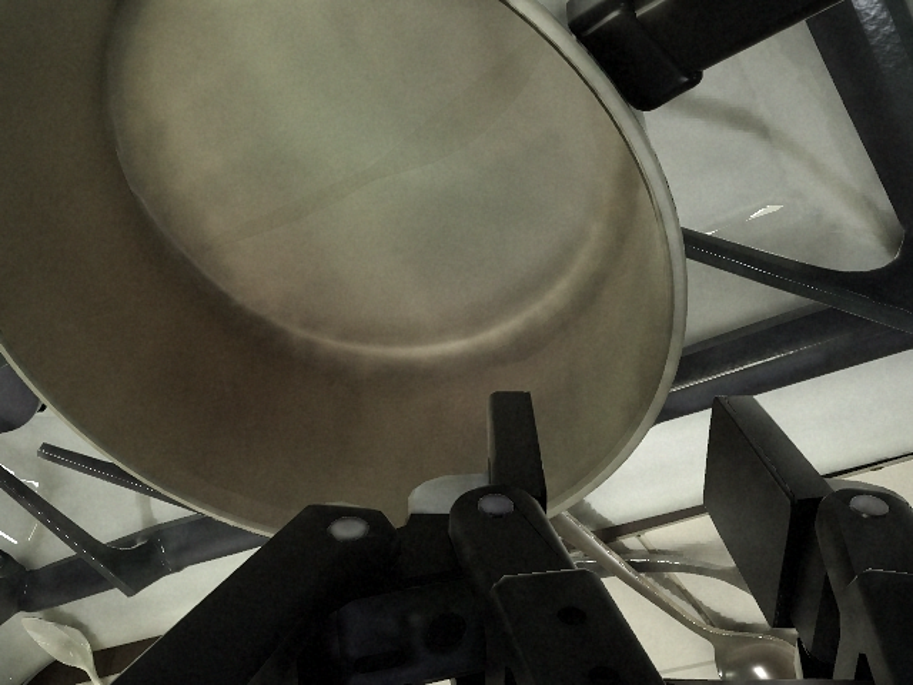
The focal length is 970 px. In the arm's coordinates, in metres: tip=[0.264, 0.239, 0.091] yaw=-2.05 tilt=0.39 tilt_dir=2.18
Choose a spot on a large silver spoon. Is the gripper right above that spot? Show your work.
Large silver spoon: pixel (735, 651)
Spot straight below the gripper: (635, 221)
Gap right in the image: about 0.065 m
Gap up in the image: about -0.207 m
Image right, in the arm's axes = (cos(yaw), sin(yaw)) = (cos(-2.05), sin(-2.05)) = (-0.461, -0.887)
Image up, in the arm's axes = (-sin(yaw), cos(yaw)) = (0.887, -0.461)
Move = gap right * image right + gap up * image up = 0.065 * (-0.461, -0.887) + (-0.207) * (0.887, -0.461) = (-0.214, 0.038) m
Target = tip + move = (0.264, 0.239) + (-0.214, 0.038) = (0.050, 0.277) m
Distance to move = sqrt((-0.214)^2 + 0.038^2) = 0.217 m
Lined up (within 0.02 m)? 0.217 >= 0.02, so no
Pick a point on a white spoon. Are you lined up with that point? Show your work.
White spoon: pixel (50, 638)
Spot straight below the gripper: (635, 221)
Gap right in the image: about -0.257 m
Gap up in the image: about -0.316 m
Image right, in the arm's axes = (cos(yaw), sin(yaw)) = (cos(-2.05), sin(-2.05)) = (-0.461, -0.887)
Image up, in the arm's axes = (-sin(yaw), cos(yaw)) = (0.887, -0.461)
Move = gap right * image right + gap up * image up = -0.257 * (-0.461, -0.887) + (-0.316) * (0.887, -0.461) = (-0.162, 0.374) m
Target = tip + move = (0.264, 0.239) + (-0.162, 0.374) = (0.102, 0.613) m
Distance to move = sqrt((-0.162)^2 + 0.374^2) = 0.408 m
Lined up (within 0.02 m)? 0.408 >= 0.02, so no
